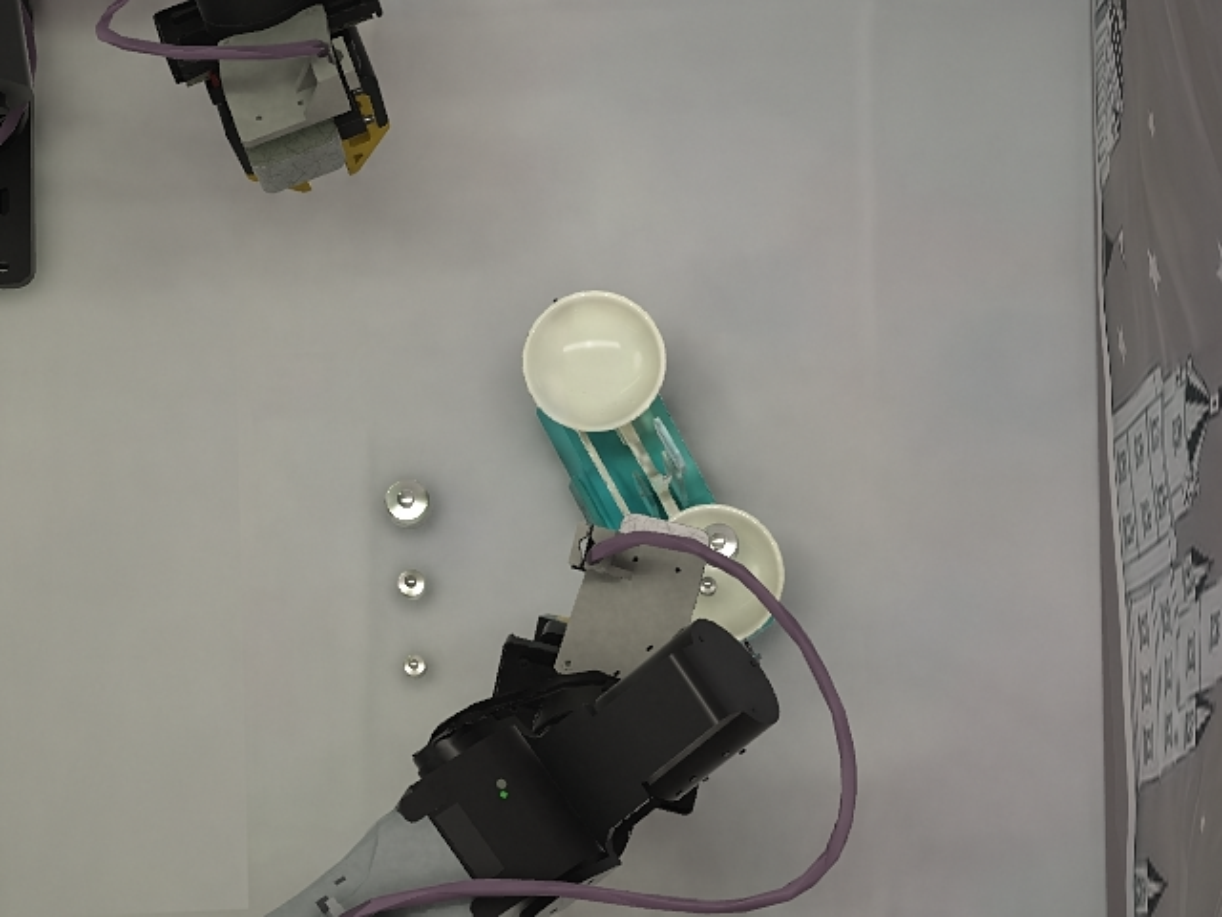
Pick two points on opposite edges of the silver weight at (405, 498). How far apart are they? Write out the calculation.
Physical size ~ 2.7 cm
Edge pixels: (397, 481), (419, 527)
Size in the image = sqrt((419 - 397)**2 + (527 - 481)**2) = 51 px
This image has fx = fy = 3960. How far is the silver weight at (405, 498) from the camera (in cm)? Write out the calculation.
Distance from the camera = focal length * physical size / size in the image = 3960 * 2.7 / 51 = 209.6 cm
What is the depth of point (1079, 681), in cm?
201.9
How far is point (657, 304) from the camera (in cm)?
206.4
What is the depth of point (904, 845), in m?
2.007
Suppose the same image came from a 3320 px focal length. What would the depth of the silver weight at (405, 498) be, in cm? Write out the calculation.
Distance from the camera = focal length * physical size / size in the image = 3320 * 2.7 / 51 = 175.8 cm
